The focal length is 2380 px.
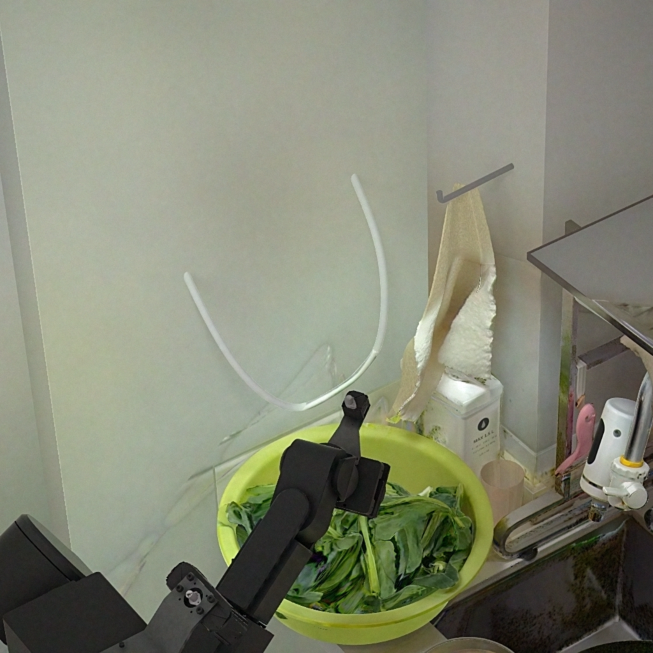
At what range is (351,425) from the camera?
2854 mm

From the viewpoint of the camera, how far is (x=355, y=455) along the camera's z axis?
2.844 meters

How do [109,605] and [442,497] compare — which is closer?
[109,605]

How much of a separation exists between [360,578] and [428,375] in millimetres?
288

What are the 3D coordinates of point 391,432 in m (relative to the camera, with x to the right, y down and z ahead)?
(0.087, 0.141, 3.172)

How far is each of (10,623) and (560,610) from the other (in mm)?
1129

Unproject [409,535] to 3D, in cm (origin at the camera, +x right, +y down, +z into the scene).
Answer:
(10.3, 26.1, 297.9)

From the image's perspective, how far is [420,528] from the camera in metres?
2.984

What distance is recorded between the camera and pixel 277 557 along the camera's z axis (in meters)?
2.712

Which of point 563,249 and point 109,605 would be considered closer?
point 109,605

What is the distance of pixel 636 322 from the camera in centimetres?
272.1

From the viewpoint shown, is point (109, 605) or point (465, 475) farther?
point (465, 475)

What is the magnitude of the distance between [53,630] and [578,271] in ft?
2.713

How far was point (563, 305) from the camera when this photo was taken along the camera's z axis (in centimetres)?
295.2

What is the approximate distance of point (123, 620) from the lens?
2.319m

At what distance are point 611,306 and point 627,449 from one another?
9.17 inches

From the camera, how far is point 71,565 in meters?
2.386
